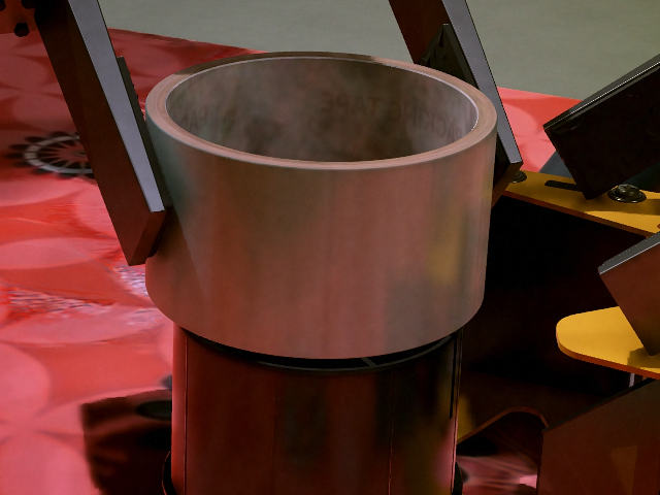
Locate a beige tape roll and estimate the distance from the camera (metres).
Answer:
(268, 225), 0.425 metres

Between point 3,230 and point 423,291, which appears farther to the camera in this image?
point 3,230

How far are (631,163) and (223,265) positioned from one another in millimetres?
141

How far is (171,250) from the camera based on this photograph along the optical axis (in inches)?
17.53

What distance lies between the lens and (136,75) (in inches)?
34.28

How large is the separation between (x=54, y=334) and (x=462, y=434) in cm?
14.4

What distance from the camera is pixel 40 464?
1.691 ft

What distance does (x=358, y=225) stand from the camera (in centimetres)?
42.5

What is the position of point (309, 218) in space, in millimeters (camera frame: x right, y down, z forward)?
(-5, -7, 423)

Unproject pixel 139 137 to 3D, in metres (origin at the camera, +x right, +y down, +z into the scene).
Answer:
(-0.045, -0.026, 0.441)

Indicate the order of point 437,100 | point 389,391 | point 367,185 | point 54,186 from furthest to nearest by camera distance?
1. point 54,186
2. point 437,100
3. point 389,391
4. point 367,185

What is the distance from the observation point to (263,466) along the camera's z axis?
0.458m

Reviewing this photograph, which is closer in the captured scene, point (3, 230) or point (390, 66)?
point (390, 66)

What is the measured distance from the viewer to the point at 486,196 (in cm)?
45.1

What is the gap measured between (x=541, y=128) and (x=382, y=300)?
0.396 m

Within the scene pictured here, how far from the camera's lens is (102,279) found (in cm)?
64.0

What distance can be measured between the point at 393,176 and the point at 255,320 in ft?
0.155

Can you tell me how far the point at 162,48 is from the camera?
915 mm
